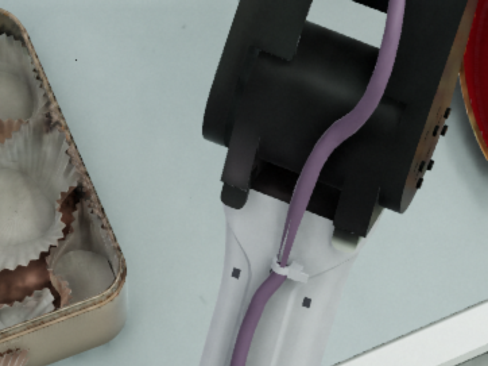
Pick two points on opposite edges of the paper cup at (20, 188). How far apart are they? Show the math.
Physical size ~ 6.3 cm
Edge pixels: (5, 137), (40, 250)
Size in pixels = sqrt((40 - 5)**2 + (250 - 137)**2) = 118 px
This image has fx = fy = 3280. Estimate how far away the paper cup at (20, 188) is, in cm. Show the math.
Depth = focal length * physical size / size in pixels = 3280 * 6.3 / 118 = 175.1 cm
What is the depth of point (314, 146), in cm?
136.0
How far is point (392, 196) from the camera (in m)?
1.370
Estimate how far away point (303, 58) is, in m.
1.369
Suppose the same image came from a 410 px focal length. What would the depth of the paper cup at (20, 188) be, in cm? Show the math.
Depth = focal length * physical size / size in pixels = 410 * 6.3 / 118 = 21.9 cm
